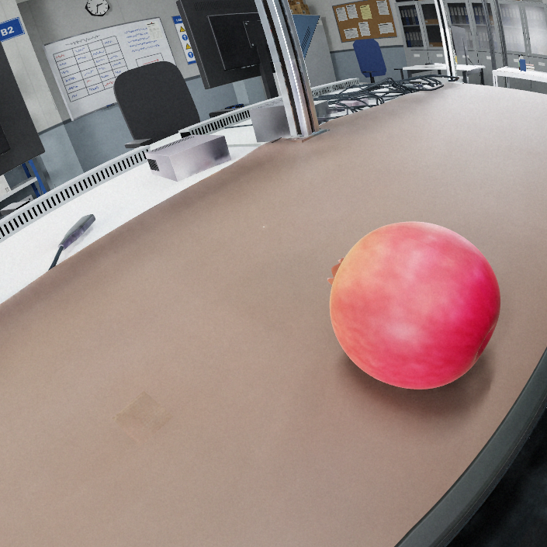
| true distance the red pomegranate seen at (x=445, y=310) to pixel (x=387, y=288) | 2.4 cm. |
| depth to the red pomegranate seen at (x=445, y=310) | 11.9 cm. |
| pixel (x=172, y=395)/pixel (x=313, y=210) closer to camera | Pixel (x=172, y=395). |
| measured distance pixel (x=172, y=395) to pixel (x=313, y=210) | 23.4 cm. |
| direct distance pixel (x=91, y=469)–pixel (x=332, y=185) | 36.4 cm. |
